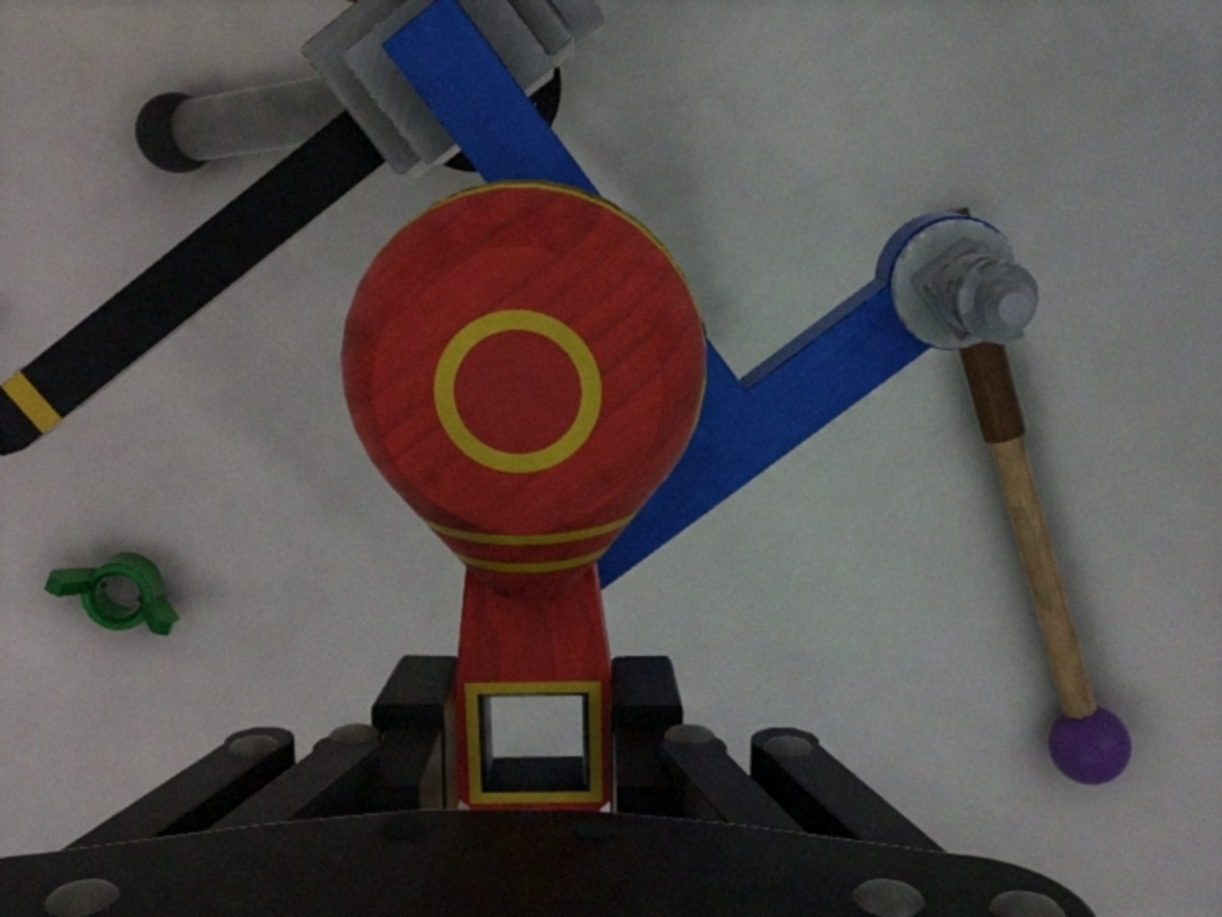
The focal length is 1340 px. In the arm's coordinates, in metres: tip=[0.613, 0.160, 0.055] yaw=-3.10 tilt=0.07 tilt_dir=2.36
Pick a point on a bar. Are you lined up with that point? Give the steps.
Bar: at (323, 167)
Where the gripper would land: (537, 672)
Offset right in the picture ≈ -0.033 m
Offset up in the picture ≈ 0.067 m
Picture right, in the arm's axes = (cos(yaw), sin(yaw)) = (cos(-3.10), sin(-3.10)) = (-0.999, -0.042)
Picture up, in the arm's axes = (-sin(yaw), cos(yaw)) = (0.042, -0.999)
Move = offset right · picture right + offset up · picture up = -0.033 · (-0.999, -0.042) + 0.067 · (0.042, -0.999) = (0.036, -0.066) m
Target = tip + move = (0.613, 0.160) + (0.036, -0.066) = (0.649, 0.094) m
Distance to move = √(0.036² + (-0.066)²) = 0.075 m
Lined up (within 0.02 m)? 0.075 ≥ 0.02, so no
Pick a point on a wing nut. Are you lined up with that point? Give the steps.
Wing nut: at (155, 612)
Where the gripper would land: (537, 672)
Offset right in the picture ≈ -0.098 m
Offset up in the picture ≈ -0.045 m, ignoring height (the point only appears above the landing spot because of the viewpoint)
Picture right, in the arm's axes = (cos(yaw), sin(yaw)) = (cos(-3.10), sin(-3.10)) = (-0.999, -0.042)
Picture up, in the arm's axes = (-sin(yaw), cos(yaw)) = (0.042, -0.999)
Move = offset right · picture right + offset up · picture up = -0.098 · (-0.999, -0.042) + (-0.045) · (0.042, -0.999) = (0.096, 0.049) m
Target = tip + move = (0.613, 0.160) + (0.096, 0.049) = (0.709, 0.209) m
Distance to move = √(0.096² + 0.049²) = 0.108 m
Lined up (within 0.02 m)? 0.108 ≥ 0.02, so no
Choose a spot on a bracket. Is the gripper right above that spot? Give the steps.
Bracket: at (750, 425)
Where the gripper would land: (537, 672)
Offset right in the picture ≈ 0.032 m
Offset up in the picture ≈ 0.030 m
Picture right, in the arm's axes = (cos(yaw), sin(yaw)) = (cos(-3.10), sin(-3.10)) = (-0.999, -0.042)
Picture up, in the arm's axes = (-sin(yaw), cos(yaw)) = (0.042, -0.999)
Move = offset right · picture right + offset up · picture up = 0.032 · (-0.999, -0.042) + 0.030 · (0.042, -0.999) = (-0.031, -0.031) m
Target = tip + move = (0.613, 0.160) + (-0.031, -0.031) = (0.582, 0.129) m
Distance to move = √((-0.031)² + (-0.031)²) = 0.044 m
Lined up (within 0.02 m)? 0.044 ≥ 0.02, so no
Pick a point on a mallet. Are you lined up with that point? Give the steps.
Mallet: at (1093, 755)
Where the gripper would land: (537, 672)
Offset right in the picture ≈ 0.147 m
Offset up in the picture ≈ -0.086 m
Picture right, in the arm's axes = (cos(yaw), sin(yaw)) = (cos(-3.10), sin(-3.10)) = (-0.999, -0.042)
Picture up, in the arm's axes = (-sin(yaw), cos(yaw)) = (0.042, -0.999)
Move = offset right · picture right + offset up · picture up = 0.147 · (-0.999, -0.042) + (-0.086) · (0.042, -0.999) = (-0.150, 0.080) m
Target = tip + move = (0.613, 0.160) + (-0.150, 0.080) = (0.463, 0.240) m
Distance to move = √((-0.150)² + 0.080²) = 0.170 m
Lined up (within 0.02 m)? 0.170 ≥ 0.02, so no
